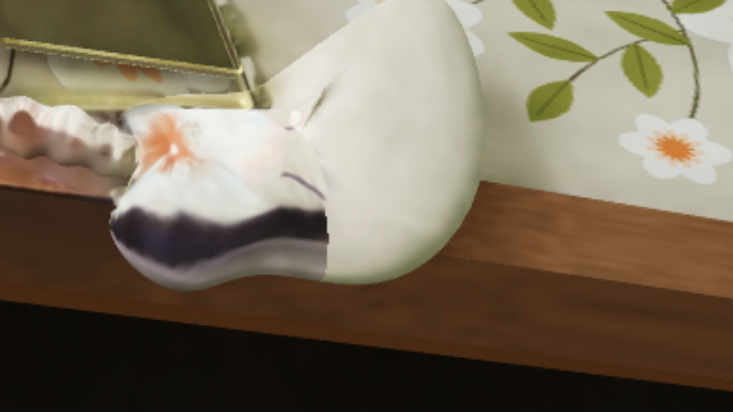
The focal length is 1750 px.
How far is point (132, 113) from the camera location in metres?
1.348

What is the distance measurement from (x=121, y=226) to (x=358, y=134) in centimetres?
19.9

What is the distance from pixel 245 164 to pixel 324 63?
13.6cm

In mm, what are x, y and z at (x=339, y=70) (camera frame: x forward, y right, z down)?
(1399, -22, -108)

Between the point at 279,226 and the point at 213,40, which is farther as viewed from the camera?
the point at 213,40

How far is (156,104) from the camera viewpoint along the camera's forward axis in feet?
4.493

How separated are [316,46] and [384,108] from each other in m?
0.115

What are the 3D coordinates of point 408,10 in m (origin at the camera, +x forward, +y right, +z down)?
(1.457, 0.035, -0.163)

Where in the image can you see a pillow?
(399,166)

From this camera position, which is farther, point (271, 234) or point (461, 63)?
point (461, 63)

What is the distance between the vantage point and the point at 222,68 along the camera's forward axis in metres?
1.408

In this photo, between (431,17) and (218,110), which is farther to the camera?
(431,17)

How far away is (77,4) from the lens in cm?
137.8

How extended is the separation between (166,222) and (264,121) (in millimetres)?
118

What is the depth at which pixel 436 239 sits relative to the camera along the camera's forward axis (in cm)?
135.0

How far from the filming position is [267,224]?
1311mm

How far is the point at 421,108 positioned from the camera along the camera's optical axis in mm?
1386

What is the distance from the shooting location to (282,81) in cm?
143.2
